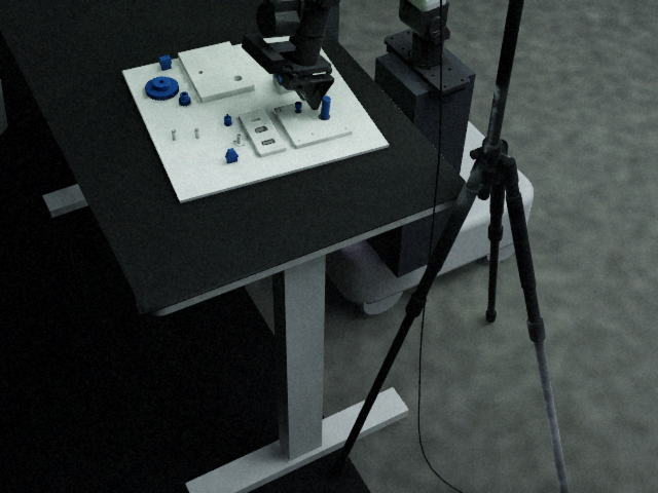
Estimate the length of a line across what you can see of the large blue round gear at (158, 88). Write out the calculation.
True size ≈ 6.2 cm
Opposite edges: (145, 88), (178, 88)
Apparent size = 178 − 145 = 33 px
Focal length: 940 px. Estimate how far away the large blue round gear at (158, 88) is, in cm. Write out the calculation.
Distance from the camera = focal length × true size ÷ apparent size = 940 × 6.2 ÷ 33 = 176.6 cm
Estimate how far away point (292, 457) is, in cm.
204.2
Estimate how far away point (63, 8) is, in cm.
195.7
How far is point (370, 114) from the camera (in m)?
1.737
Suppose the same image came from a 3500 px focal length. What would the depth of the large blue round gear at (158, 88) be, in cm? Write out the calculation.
Distance from the camera = focal length × true size ÷ apparent size = 3500 × 6.2 ÷ 33 = 657.6 cm
